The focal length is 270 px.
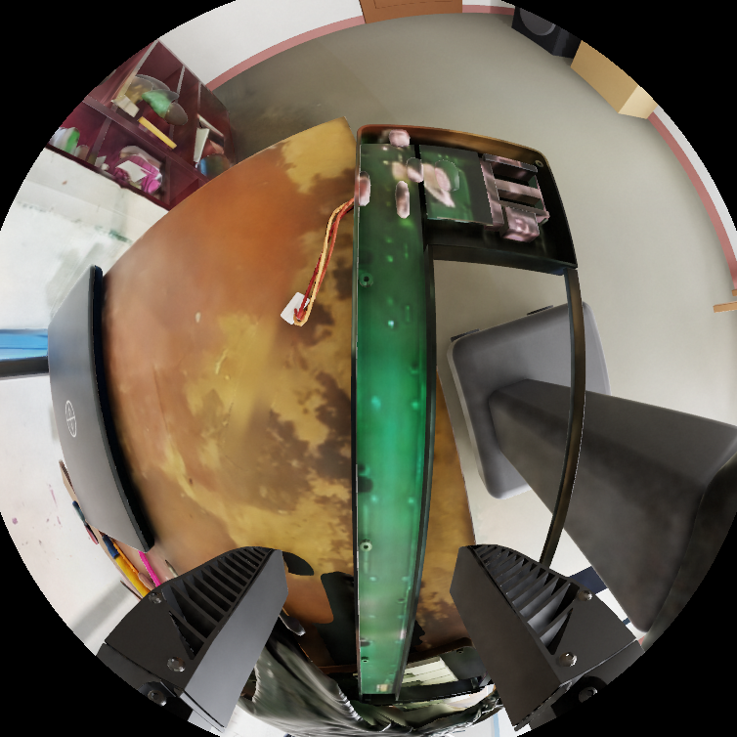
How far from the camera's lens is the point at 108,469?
0.601 ft

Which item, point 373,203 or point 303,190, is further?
point 303,190

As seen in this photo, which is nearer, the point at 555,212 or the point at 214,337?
the point at 555,212

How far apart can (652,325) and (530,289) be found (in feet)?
2.191

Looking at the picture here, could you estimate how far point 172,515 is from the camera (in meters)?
0.193

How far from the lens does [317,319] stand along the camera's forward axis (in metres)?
0.157

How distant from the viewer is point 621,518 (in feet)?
0.440

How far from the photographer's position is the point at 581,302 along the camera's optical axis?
0.115 metres

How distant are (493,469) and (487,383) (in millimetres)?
231

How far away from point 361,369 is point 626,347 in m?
1.202

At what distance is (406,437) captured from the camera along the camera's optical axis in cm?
11.9

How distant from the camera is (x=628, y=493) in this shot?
0.129 meters

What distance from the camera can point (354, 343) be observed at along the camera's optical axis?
0.115m

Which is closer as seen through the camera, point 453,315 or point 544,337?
point 544,337

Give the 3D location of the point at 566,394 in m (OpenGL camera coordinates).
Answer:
(0.327, -0.042, -0.365)

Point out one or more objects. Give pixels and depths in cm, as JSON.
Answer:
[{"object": "dark grey laptop", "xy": [100, 481], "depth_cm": 19.1}]

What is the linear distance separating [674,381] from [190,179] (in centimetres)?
213.4

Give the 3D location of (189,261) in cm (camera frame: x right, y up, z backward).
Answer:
(-14.5, 8.7, -17.5)
